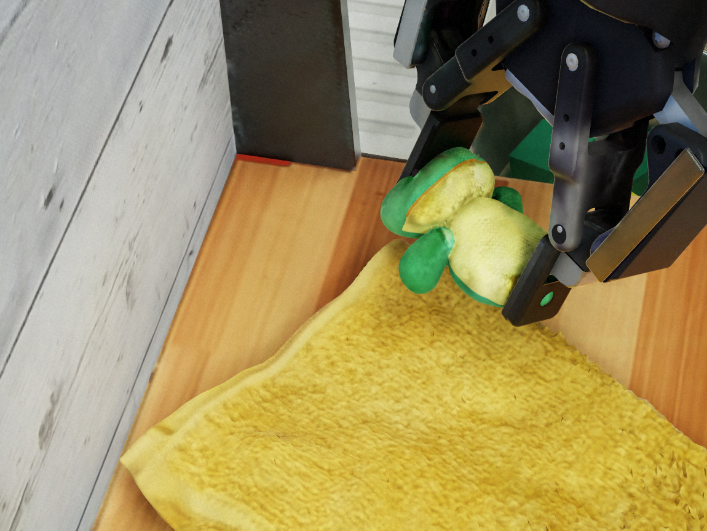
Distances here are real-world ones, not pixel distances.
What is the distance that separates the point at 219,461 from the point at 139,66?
0.135 m

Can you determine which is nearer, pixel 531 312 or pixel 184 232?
pixel 531 312

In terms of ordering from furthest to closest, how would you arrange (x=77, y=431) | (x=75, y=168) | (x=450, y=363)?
(x=450, y=363), (x=77, y=431), (x=75, y=168)

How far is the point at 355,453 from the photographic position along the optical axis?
629 millimetres

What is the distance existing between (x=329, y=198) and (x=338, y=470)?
0.156 meters

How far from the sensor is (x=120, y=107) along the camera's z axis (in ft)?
1.984

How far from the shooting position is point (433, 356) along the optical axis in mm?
662

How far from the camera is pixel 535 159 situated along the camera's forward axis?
85.4 centimetres

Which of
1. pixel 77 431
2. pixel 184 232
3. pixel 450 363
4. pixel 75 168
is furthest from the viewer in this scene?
pixel 184 232

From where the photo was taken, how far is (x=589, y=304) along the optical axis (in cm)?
70.5

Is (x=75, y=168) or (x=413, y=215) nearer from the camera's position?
(x=75, y=168)

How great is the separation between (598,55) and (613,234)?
0.055 metres

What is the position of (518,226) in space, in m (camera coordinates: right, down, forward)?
(0.057, -0.013, 0.639)

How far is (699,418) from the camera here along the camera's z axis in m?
0.667

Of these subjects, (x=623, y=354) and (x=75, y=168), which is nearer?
(x=75, y=168)

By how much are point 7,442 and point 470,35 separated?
0.219 m

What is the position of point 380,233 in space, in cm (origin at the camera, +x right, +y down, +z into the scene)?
(1.0, -1.3, 73.2)

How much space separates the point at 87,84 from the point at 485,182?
0.153 m

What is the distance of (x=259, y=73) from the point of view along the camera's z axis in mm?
727

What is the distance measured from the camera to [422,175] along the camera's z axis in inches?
25.43

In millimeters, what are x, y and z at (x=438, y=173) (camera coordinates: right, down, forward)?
(29, -32, 643)

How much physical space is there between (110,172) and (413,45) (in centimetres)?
11.3

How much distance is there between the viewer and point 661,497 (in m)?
0.622
